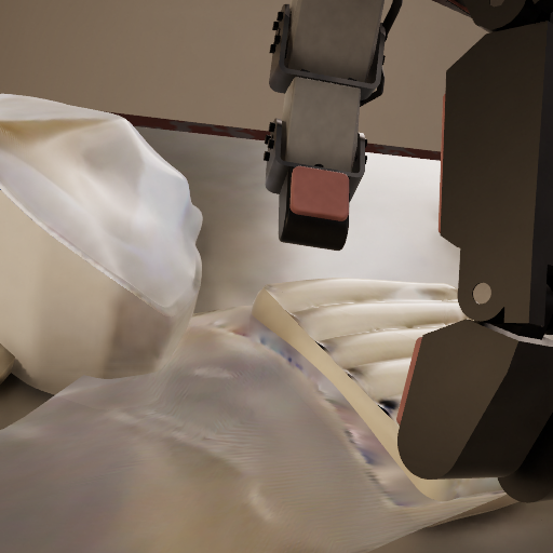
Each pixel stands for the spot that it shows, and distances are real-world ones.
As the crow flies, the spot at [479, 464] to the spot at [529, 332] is 2.7 cm.
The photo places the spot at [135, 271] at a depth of 29.4 cm.
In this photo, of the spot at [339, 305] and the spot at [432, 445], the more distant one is the spot at [339, 305].
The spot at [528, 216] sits 17.5 cm from the camera.
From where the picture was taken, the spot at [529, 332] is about 18.6 cm away.
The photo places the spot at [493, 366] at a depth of 17.7 cm.
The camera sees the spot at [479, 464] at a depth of 18.6 cm.
